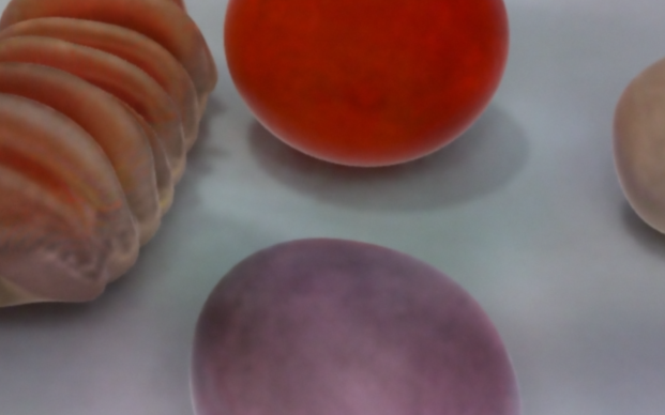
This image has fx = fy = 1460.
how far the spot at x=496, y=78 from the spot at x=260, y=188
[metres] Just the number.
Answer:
0.077
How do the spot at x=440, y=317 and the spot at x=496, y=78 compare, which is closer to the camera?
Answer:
spot at x=440, y=317
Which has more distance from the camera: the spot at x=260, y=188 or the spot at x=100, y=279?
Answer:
spot at x=260, y=188
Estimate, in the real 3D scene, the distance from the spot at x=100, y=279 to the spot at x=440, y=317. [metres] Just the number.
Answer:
0.114
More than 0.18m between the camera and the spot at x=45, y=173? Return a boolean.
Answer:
True
